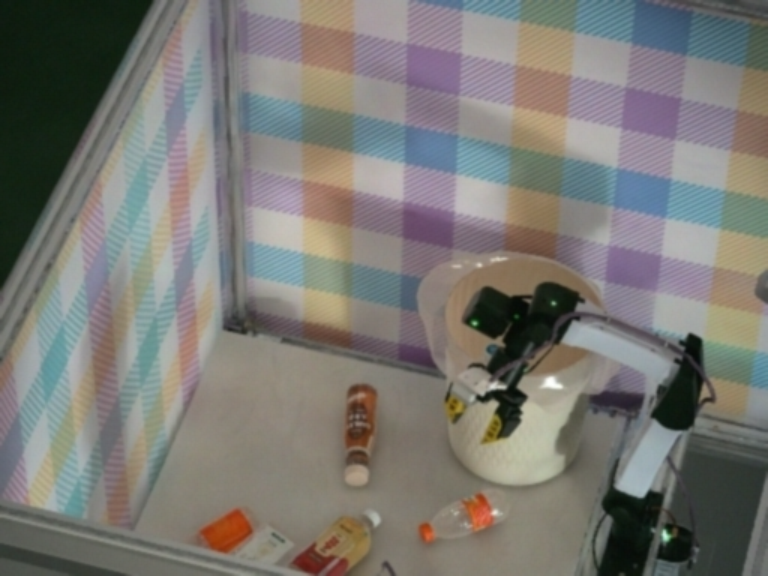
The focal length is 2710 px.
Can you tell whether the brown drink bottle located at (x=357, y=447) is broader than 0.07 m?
no

